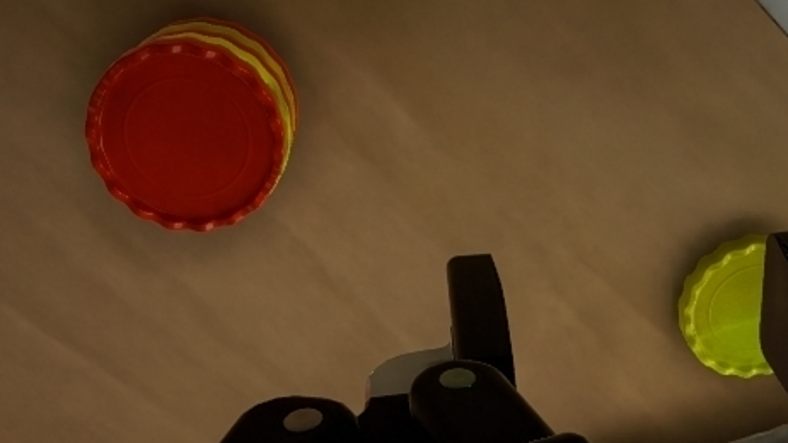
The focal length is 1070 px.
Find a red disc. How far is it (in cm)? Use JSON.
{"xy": [219, 161], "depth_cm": 18.1}
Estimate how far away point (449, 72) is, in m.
0.205
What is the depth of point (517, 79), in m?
0.207
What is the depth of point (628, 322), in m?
0.236
